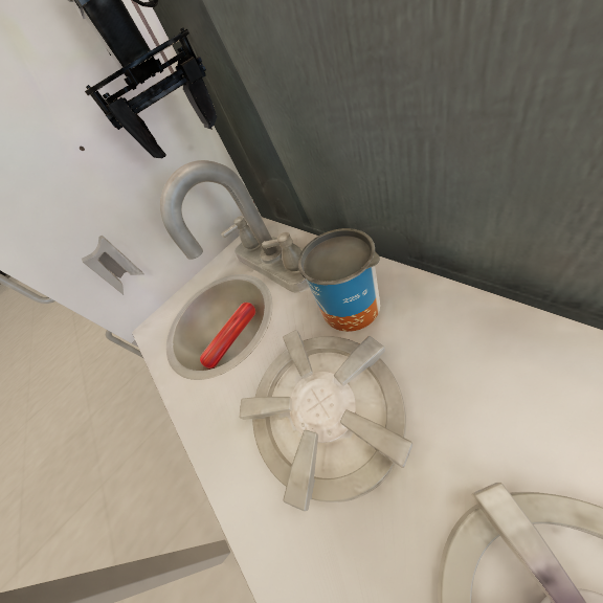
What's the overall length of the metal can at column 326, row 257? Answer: 0.100 m
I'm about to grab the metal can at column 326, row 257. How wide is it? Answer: 0.063 m
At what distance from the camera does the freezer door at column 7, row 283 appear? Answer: 0.311 m
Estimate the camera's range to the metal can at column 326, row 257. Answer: 0.220 m
